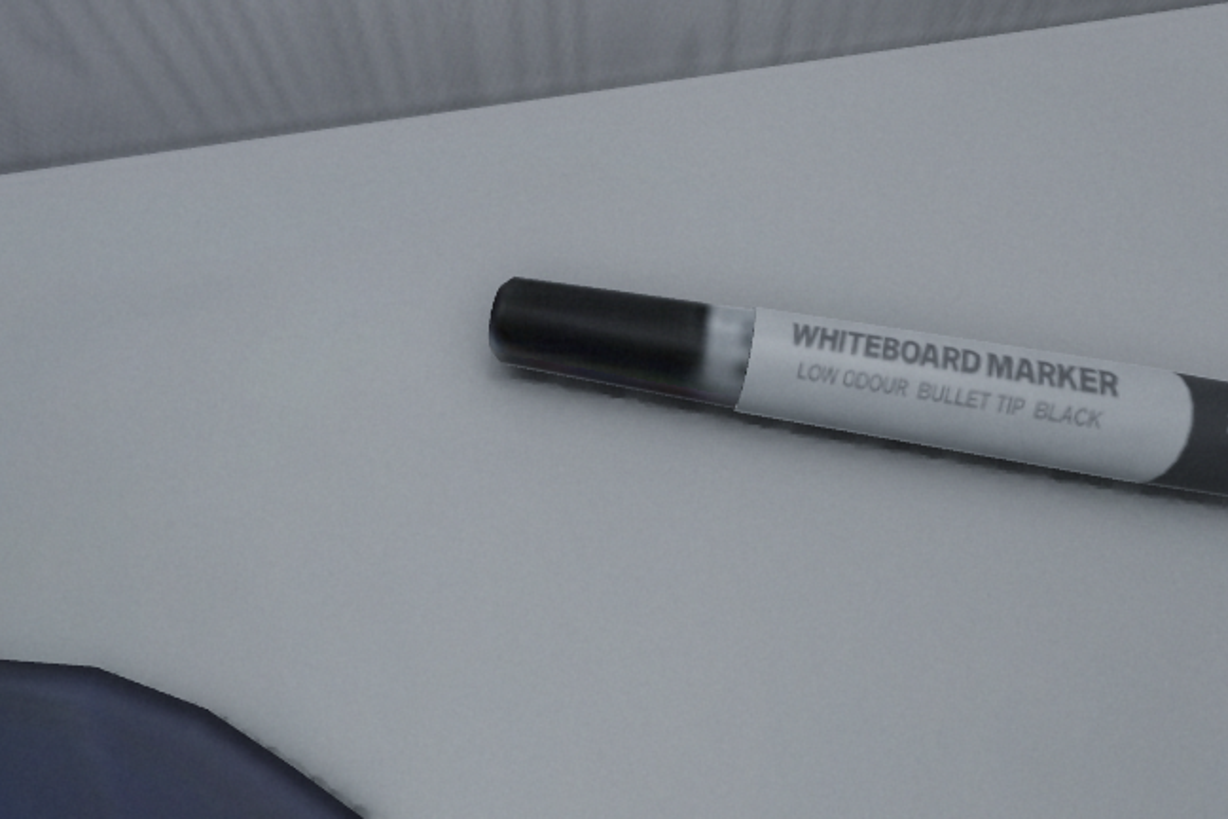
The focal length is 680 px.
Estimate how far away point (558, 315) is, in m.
0.117
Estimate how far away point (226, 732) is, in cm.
9.2
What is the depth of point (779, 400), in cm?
11.2
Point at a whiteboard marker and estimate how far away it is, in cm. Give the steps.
Location: (1035, 408)
Opposite edges: (1001, 458), (1020, 347)
Size in the image = √((1020 - 1001)² + (458 - 347)²) = 113 px
Physical size ≈ 1.8 cm
Distance = focal length × physical size / size in the image = 680 × 1.8 / 113 = 10.8 cm
